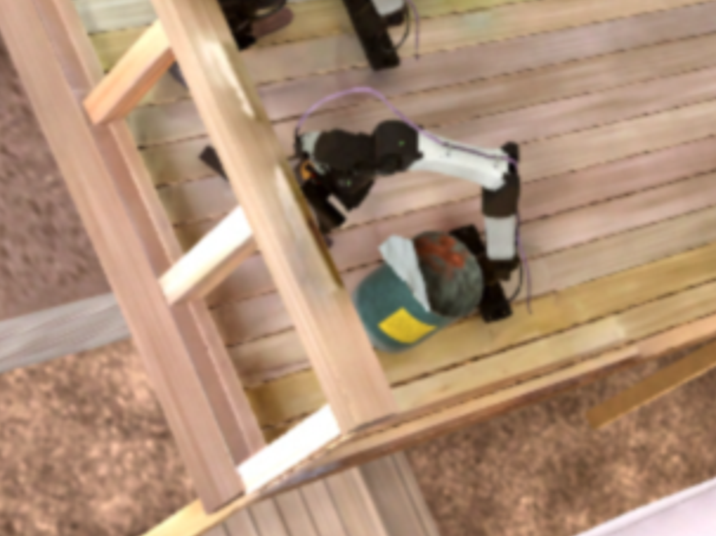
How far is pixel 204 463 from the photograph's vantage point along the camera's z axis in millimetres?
3328

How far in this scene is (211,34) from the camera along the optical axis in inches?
121.49

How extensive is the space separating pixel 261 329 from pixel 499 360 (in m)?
0.527

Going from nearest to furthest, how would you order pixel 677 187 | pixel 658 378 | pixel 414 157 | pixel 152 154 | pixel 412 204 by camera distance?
pixel 414 157 < pixel 152 154 < pixel 412 204 < pixel 677 187 < pixel 658 378

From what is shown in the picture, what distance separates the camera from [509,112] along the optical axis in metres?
4.004

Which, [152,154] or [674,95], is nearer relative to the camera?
[152,154]

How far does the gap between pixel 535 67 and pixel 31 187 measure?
1.120 m

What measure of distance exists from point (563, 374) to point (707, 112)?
35.47 inches

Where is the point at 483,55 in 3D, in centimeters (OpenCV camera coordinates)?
(26.6, -45.1, 403.1)

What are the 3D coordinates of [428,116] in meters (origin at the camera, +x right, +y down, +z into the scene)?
(0.144, -0.309, 3.881)

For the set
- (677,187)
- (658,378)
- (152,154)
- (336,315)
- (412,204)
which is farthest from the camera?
(658,378)

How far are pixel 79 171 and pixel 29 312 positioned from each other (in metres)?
0.701

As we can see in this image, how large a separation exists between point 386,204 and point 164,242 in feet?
1.844

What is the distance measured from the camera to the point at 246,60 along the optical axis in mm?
3694

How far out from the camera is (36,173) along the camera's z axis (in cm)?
418.1

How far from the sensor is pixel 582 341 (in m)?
3.855

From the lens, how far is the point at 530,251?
3879 millimetres

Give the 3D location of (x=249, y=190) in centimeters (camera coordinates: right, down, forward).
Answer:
(-17.1, -12.3, 301.5)

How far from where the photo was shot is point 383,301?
3.486 meters

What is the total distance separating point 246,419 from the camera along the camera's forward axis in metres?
3.282

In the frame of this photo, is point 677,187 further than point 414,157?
Yes

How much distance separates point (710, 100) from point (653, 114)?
0.680 ft

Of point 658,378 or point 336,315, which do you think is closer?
point 336,315
